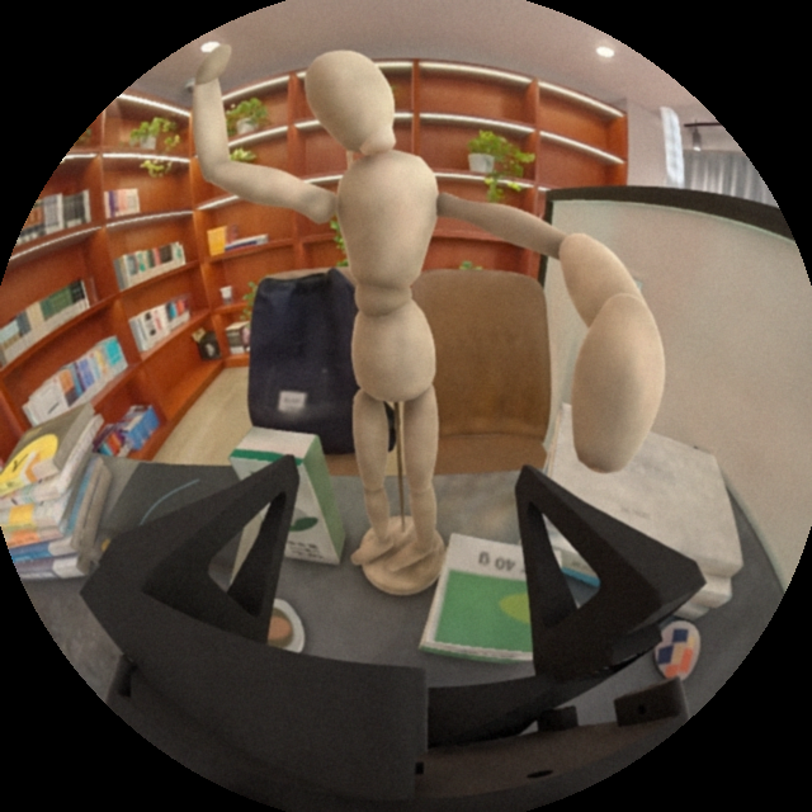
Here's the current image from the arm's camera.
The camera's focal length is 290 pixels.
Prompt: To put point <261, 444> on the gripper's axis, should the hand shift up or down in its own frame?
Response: down

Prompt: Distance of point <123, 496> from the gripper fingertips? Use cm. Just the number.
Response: 38.2

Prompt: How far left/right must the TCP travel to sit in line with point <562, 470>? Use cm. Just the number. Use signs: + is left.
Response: -13.1

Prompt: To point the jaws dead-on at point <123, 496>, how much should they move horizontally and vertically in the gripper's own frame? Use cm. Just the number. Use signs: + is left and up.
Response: (35.4, -13.6)

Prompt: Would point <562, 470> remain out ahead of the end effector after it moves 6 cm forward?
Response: yes

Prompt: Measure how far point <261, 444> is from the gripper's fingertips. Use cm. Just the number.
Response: 11.2

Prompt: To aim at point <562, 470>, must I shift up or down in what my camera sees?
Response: down

